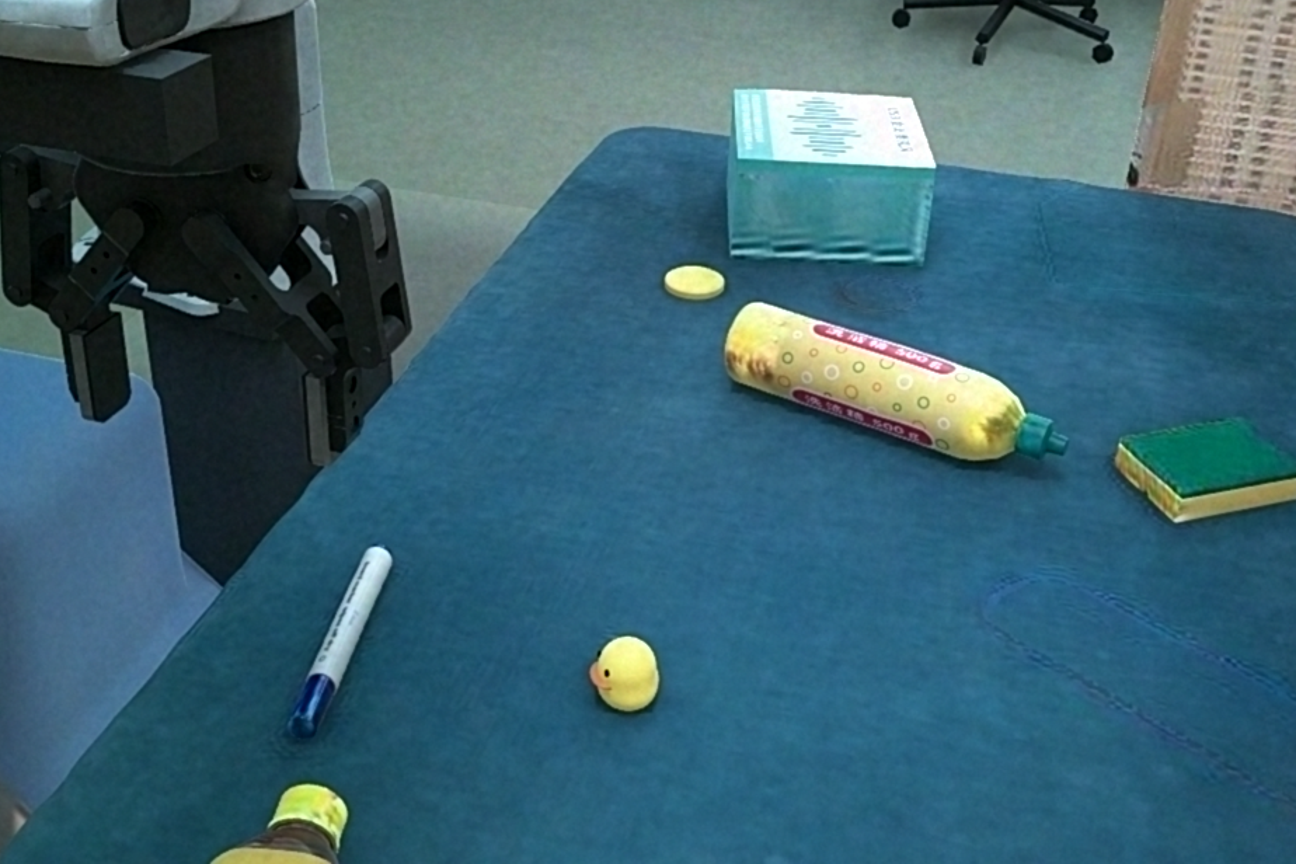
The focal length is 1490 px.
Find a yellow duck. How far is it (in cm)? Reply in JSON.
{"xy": [637, 665], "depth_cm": 77.4}
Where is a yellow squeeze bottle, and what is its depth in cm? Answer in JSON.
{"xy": [950, 397], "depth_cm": 98.4}
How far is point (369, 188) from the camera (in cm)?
49.3
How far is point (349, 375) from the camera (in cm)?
51.9
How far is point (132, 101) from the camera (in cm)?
40.7
